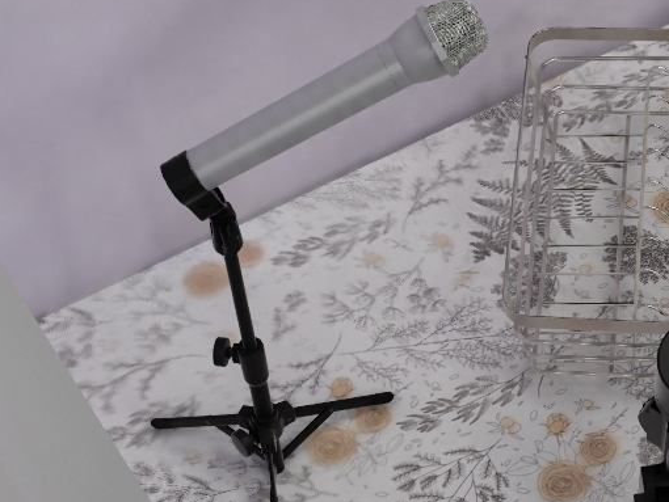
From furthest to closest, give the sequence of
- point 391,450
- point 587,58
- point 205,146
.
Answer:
point 587,58, point 391,450, point 205,146

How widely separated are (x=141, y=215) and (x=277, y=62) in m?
0.169

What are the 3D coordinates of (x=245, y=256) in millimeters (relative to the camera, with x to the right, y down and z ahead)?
(-73, 4, 2147)

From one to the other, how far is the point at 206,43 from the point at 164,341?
0.252m

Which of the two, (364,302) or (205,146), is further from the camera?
(364,302)

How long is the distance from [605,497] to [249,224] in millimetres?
404

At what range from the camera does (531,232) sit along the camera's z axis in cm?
206.1

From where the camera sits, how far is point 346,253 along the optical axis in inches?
84.15

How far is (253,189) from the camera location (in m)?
2.153

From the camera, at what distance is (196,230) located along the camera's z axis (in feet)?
7.053

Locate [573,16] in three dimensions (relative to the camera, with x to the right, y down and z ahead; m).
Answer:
(0.204, -0.200, 2.214)

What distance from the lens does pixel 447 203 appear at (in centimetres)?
216.2

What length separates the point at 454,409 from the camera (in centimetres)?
202.4

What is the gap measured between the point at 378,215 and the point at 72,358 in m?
0.281

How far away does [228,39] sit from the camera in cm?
202.1

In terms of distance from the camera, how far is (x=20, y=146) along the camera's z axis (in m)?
1.982

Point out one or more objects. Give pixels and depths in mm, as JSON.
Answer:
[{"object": "grey microphone", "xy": [392, 71], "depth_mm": 1698}, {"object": "black microphone stand", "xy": [186, 185], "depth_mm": 1723}, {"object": "metal wire dish rack", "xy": [597, 328], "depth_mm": 1928}]
